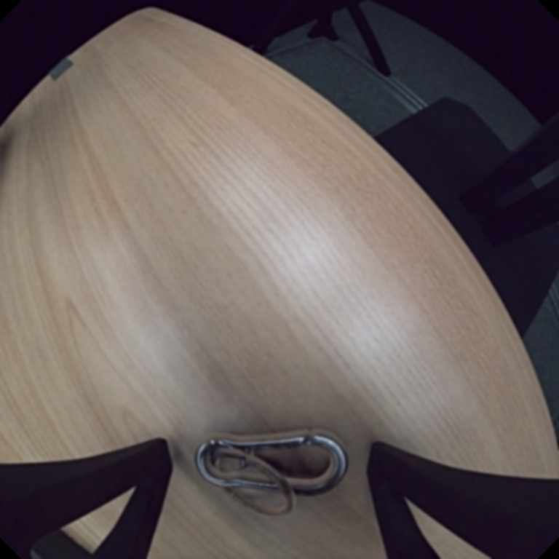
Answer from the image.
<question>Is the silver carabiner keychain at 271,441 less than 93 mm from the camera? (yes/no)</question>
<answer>yes</answer>
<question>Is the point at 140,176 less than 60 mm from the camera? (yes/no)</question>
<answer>no</answer>
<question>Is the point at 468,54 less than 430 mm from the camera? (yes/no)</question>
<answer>no</answer>
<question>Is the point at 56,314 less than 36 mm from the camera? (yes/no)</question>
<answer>no</answer>
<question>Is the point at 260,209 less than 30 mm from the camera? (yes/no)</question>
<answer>no</answer>
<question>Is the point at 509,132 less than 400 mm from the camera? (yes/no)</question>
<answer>no</answer>
